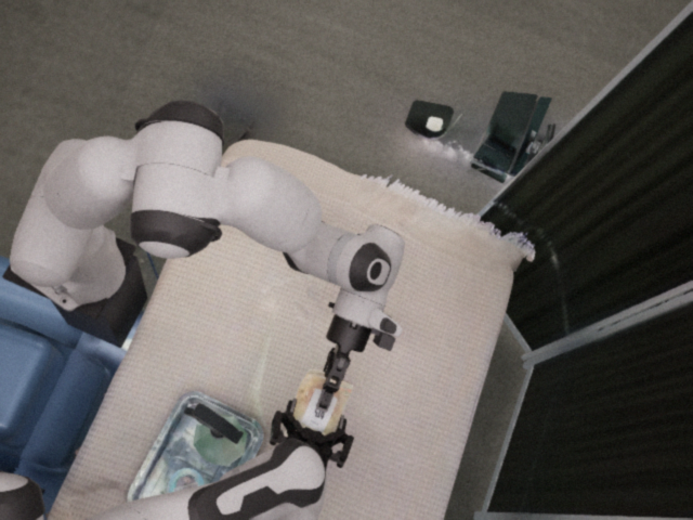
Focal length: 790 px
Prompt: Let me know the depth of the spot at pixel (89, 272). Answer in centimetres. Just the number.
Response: 146

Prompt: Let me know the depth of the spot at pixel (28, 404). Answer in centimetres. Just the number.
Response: 153

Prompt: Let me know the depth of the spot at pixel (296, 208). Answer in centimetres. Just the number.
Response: 110

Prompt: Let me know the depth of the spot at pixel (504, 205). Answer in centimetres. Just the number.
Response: 216

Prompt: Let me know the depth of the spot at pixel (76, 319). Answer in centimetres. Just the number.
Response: 179

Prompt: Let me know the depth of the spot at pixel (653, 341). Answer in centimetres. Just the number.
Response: 174

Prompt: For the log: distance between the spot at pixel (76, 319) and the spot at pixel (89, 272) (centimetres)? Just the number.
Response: 37

